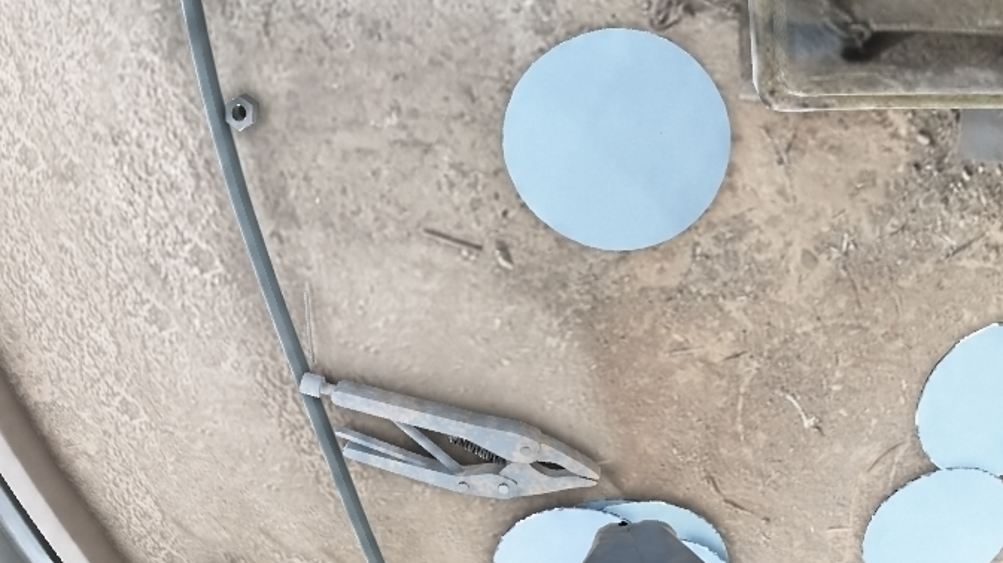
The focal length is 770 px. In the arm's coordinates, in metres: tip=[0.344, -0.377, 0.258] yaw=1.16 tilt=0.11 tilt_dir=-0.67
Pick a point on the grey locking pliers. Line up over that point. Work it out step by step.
Grey locking pliers: pixel (522, 443)
Going straight down, the gripper lands at: (634, 112)
Offset right in the image ≈ -0.064 m
Offset up in the image ≈ -0.193 m
Image right, in the arm's axes = (cos(yaw), sin(yaw)) = (cos(1.16), sin(1.16)) = (0.399, 0.917)
Image up, in the arm's axes = (-sin(yaw), cos(yaw)) = (-0.917, 0.399)
Move = offset right · image right + offset up · image up = -0.064 · (0.399, 0.917) + (-0.193) · (-0.917, 0.399) = (0.151, -0.136) m
New position = tip + move = (0.344, -0.377) + (0.151, -0.136) = (0.495, -0.513) m
Length of the move = √(0.151² + (-0.136)²) = 0.203 m
Already lined up (within 0.02 m)? 0.203 ≥ 0.02, so no
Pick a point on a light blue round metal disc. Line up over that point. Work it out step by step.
Light blue round metal disc: pixel (638, 145)
Going straight down, the gripper lands at: (634, 112)
Offset right in the image ≈ 0.002 m
Offset up in the image ≈ -0.018 m
Image right, in the arm's axes = (cos(yaw), sin(yaw)) = (cos(1.16), sin(1.16)) = (0.399, 0.917)
Image up, in the arm's axes = (-sin(yaw), cos(yaw)) = (-0.917, 0.399)
Move = offset right · image right + offset up · image up = 0.002 · (0.399, 0.917) + (-0.018) · (-0.917, 0.399) = (0.017, -0.005) m
New position = tip + move = (0.344, -0.377) + (0.017, -0.005) = (0.361, -0.382) m
Length of the move = √(0.017² + (-0.005)²) = 0.018 m
Already lined up (within 0.02 m)? 0.018 < 0.02, so yes
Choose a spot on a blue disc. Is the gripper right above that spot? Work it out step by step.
Blue disc: pixel (988, 385)
Going straight down, the gripper lands at: (634, 112)
Offset right in the image ≈ 0.226 m
Offset up in the image ≈ -0.155 m
Image right, in the arm's axes = (cos(yaw), sin(yaw)) = (cos(1.16), sin(1.16)) = (0.399, 0.917)
Image up, in the arm's axes = (-sin(yaw), cos(yaw)) = (-0.917, 0.399)
Move = offset right · image right + offset up · image up = 0.226 · (0.399, 0.917) + (-0.155) · (-0.917, 0.399) = (0.232, 0.145) m
New position = tip + move = (0.344, -0.377) + (0.232, 0.145) = (0.576, -0.232) m
Length of the move = √(0.232² + 0.145²) = 0.274 m
Lined up (within 0.02 m)? 0.274 ≥ 0.02, so no
